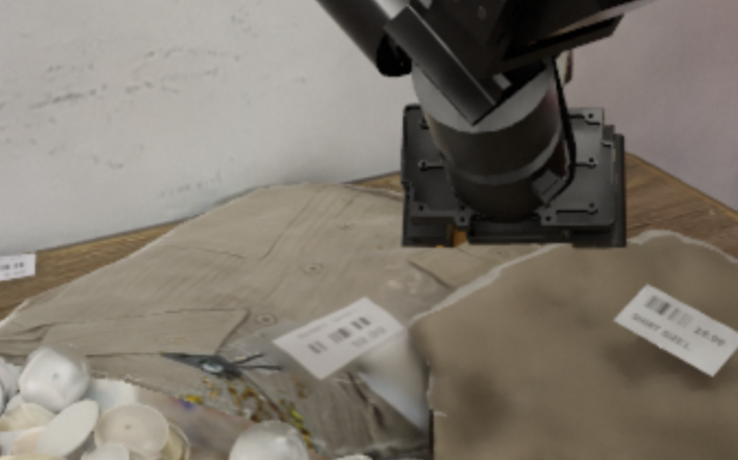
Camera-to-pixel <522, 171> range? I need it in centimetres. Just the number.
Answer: 54
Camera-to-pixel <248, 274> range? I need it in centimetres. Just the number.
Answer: 84
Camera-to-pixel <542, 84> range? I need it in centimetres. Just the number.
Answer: 49
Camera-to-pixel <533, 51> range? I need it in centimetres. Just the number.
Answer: 48
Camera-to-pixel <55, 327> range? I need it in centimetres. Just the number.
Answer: 77
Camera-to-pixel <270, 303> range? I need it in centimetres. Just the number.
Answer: 80
